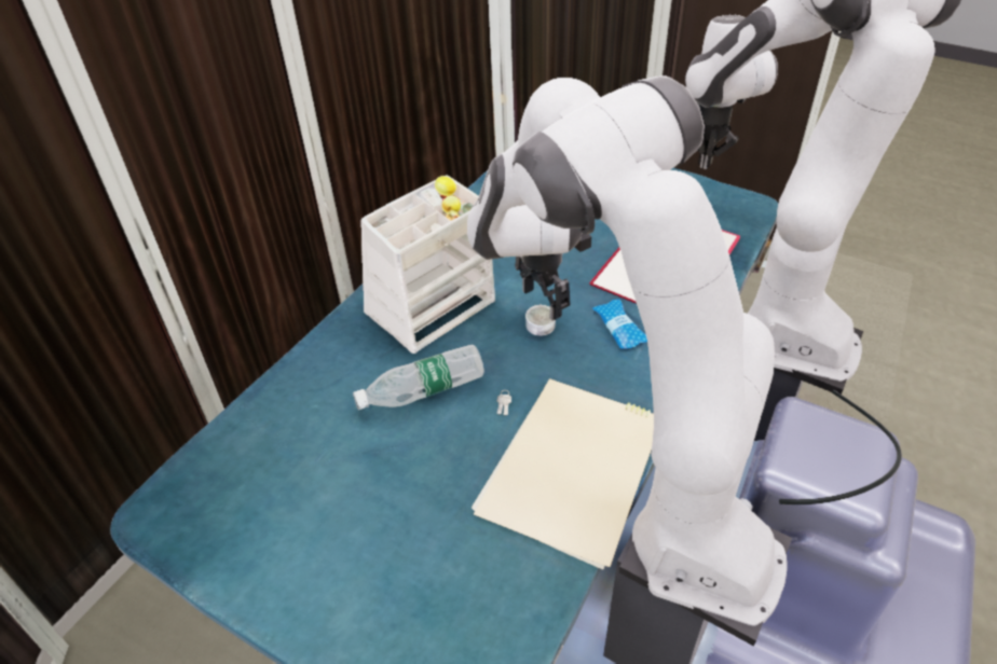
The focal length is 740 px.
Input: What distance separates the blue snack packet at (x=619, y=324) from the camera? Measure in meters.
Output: 1.4 m
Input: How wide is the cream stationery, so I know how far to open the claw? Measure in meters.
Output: 0.2 m
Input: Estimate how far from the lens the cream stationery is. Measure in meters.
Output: 1.2 m
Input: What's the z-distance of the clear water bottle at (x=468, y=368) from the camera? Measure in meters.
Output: 1.3 m
